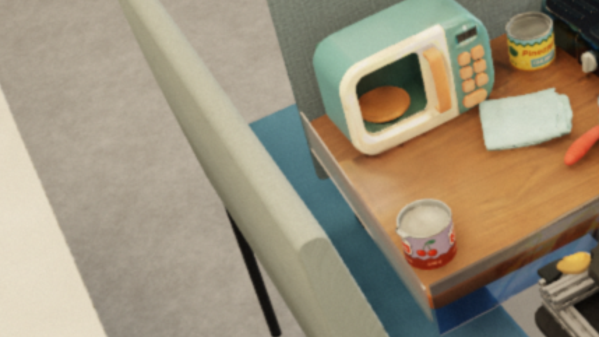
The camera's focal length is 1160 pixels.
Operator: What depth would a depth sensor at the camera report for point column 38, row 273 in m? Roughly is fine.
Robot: It's 1.5 metres away.
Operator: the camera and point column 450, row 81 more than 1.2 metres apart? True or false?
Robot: true
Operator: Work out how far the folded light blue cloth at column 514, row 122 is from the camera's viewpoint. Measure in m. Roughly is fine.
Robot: Depth: 1.6 metres.
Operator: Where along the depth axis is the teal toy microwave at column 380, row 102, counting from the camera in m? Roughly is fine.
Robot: It's roughly 1.5 metres from the lens.
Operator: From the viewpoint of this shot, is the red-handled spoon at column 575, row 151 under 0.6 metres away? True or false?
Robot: false
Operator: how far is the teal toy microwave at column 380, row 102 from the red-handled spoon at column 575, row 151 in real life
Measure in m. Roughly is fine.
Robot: ~0.3 metres
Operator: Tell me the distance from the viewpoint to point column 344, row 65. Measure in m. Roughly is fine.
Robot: Close to 1.5 metres.
